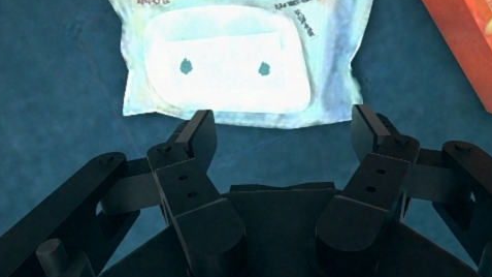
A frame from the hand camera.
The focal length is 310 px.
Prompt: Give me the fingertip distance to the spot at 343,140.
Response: 5.2in.

